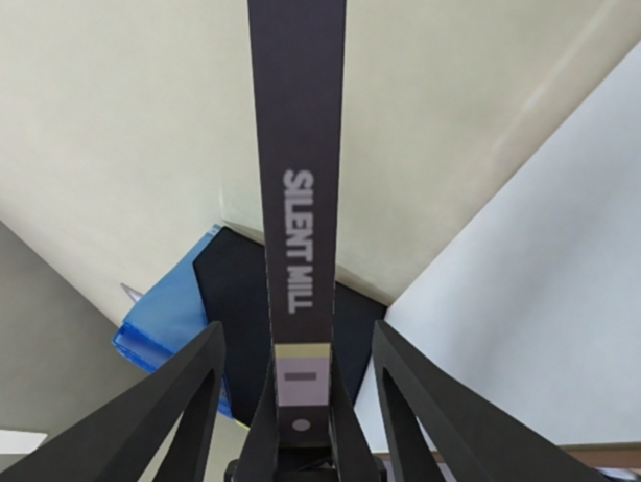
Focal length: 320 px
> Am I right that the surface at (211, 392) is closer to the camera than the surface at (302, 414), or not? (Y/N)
Y
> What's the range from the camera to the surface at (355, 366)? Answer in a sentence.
The distance from the camera to the surface at (355, 366) is 0.481 metres.
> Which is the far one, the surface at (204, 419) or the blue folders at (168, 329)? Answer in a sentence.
Between the blue folders at (168, 329) and the surface at (204, 419), the one that lies farther from the camera is the blue folders at (168, 329).
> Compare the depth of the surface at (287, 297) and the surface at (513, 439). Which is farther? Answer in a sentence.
Between the surface at (287, 297) and the surface at (513, 439), the more distant from the lens is the surface at (287, 297).
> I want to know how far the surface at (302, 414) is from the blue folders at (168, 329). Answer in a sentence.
The Euclidean distance from the surface at (302, 414) to the blue folders at (168, 329) measures 0.354 metres.
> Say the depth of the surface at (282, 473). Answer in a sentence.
The surface at (282, 473) sits 0.167 metres from the camera.
